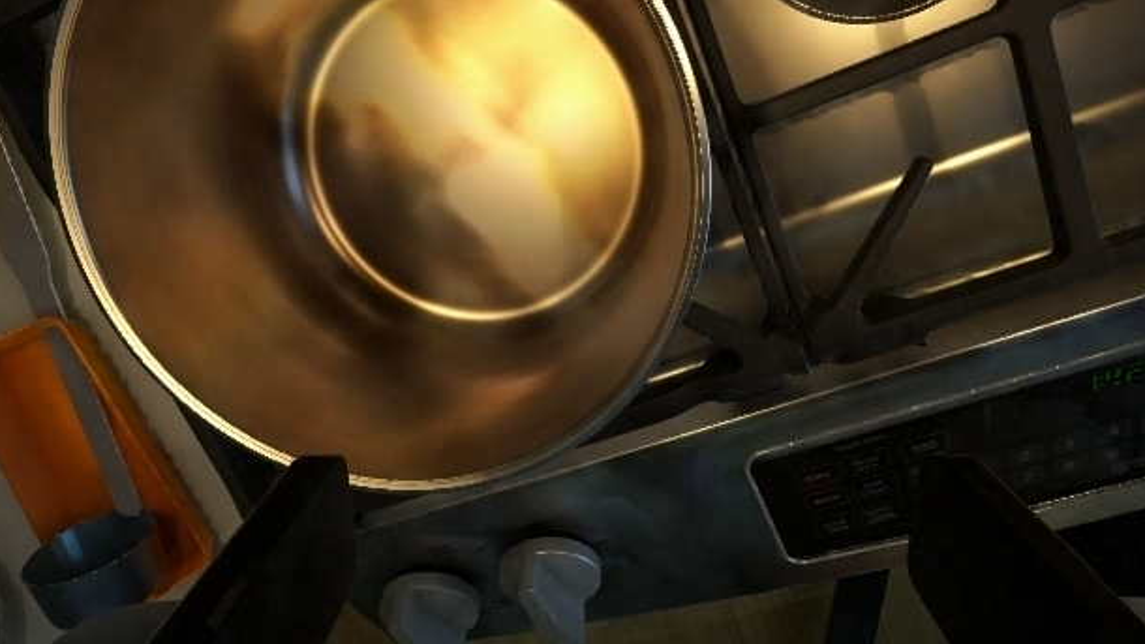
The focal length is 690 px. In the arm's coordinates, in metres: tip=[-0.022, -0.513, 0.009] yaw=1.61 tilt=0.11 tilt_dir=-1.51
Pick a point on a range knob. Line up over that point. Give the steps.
Range knob: at (438, 622)
Where the gripper would land: (649, 286)
Error right in the picture ≈ -0.105 m
Error up in the picture ≈ -0.207 m
Picture right, in the arm's axes = (cos(yaw), sin(yaw)) = (cos(1.61), sin(1.61)) = (-0.039, 0.999)
Picture up, in the arm's axes = (-sin(yaw), cos(yaw)) = (-0.999, -0.039)
Move = error right * picture right + error up * picture up = -0.105 * (-0.039, 0.999) + (-0.207) * (-0.999, -0.039) = (0.211, -0.097) m
Goal = tip + move = (-0.022, -0.513) + (0.211, -0.097) = (0.189, -0.610) m
Distance to move = sqrt(0.211^2 + (-0.097)^2) = 0.232 m
Already lined up (within 0.02 m)? 0.232 >= 0.02, so no
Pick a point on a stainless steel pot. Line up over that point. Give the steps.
Stainless steel pot: at (340, 224)
Where the gripper would land: (649, 286)
Error right in the picture ≈ -0.127 m
Error up in the picture ≈ 0.004 m
Picture right, in the arm's axes = (cos(yaw), sin(yaw)) = (cos(1.61), sin(1.61)) = (-0.039, 0.999)
Picture up, in the arm's axes = (-sin(yaw), cos(yaw)) = (-0.999, -0.039)
Move = error right * picture right + error up * picture up = -0.127 * (-0.039, 0.999) + 0.004 * (-0.999, -0.039) = (0.001, -0.127) m
Goal = tip + move = (-0.022, -0.513) + (0.001, -0.127) = (-0.021, -0.640) m
Distance to move = sqrt(0.001^2 + (-0.127)^2) = 0.127 m
Already lined up (within 0.02 m)? 0.127 >= 0.02, so no
